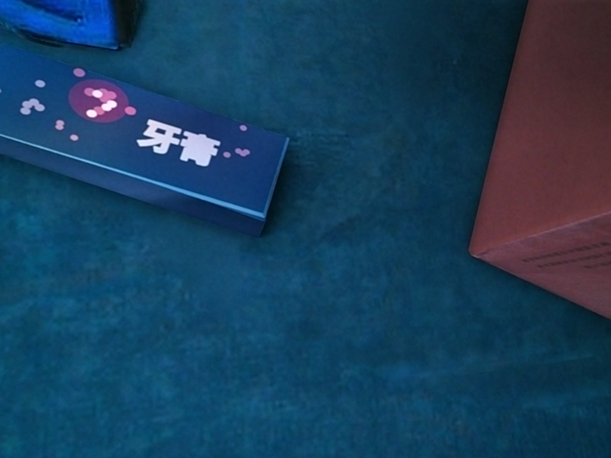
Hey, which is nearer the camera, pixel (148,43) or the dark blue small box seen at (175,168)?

the dark blue small box seen at (175,168)

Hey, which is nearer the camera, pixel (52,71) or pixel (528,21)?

pixel (52,71)

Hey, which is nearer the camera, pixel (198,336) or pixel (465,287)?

pixel (198,336)

